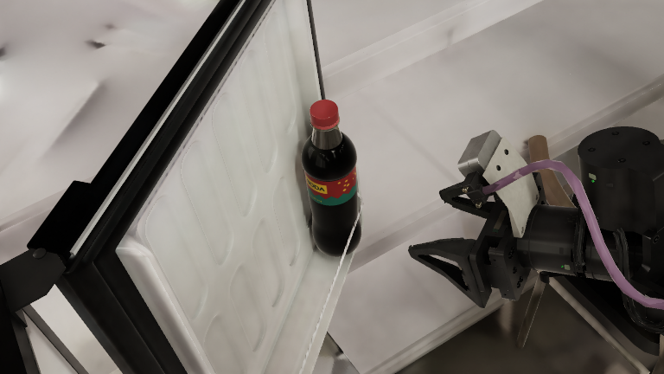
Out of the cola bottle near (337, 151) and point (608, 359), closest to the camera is the cola bottle near (337, 151).
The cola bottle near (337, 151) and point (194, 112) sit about 9.6 inches from each other.
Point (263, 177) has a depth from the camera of 27.5 inches.
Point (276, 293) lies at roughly 31.8 inches from the camera.
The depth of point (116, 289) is 18.2 inches.
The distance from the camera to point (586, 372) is 64.0 inches.
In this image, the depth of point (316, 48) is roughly 30.3 inches.
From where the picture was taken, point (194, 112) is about 20.8 inches away.
